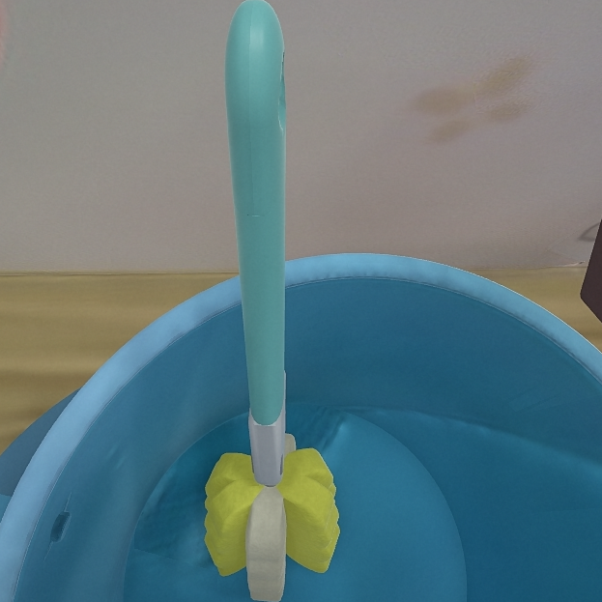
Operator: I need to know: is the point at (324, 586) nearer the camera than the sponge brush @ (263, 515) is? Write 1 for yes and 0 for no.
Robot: 0
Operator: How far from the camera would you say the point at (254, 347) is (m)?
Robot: 0.150
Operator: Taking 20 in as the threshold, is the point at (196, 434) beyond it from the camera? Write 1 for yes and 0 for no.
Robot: 0
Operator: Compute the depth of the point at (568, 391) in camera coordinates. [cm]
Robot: 20.6
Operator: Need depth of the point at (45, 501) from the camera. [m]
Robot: 0.153
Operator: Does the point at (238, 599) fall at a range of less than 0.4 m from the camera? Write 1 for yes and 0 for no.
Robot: 1
